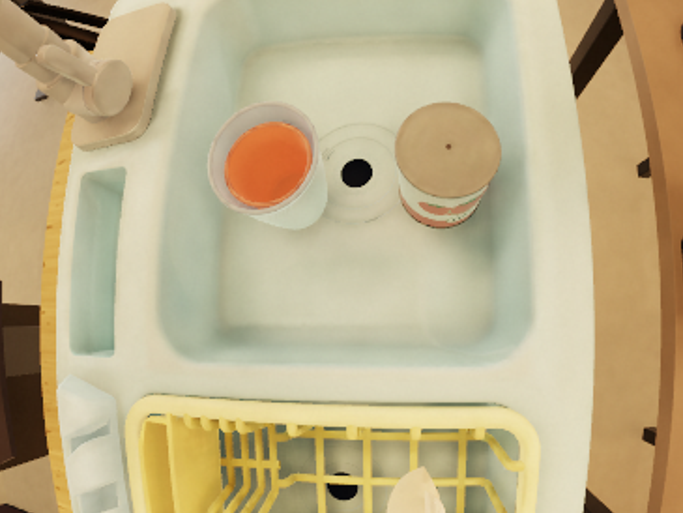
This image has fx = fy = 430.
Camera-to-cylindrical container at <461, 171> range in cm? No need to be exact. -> Roughly 17 cm.
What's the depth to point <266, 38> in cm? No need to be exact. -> Looks like 26 cm.
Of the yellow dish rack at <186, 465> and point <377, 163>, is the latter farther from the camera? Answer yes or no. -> yes
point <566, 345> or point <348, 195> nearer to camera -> Looks like point <566, 345>.
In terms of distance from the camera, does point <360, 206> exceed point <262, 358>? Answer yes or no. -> yes
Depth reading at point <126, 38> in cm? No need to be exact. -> Roughly 21 cm from the viewpoint.
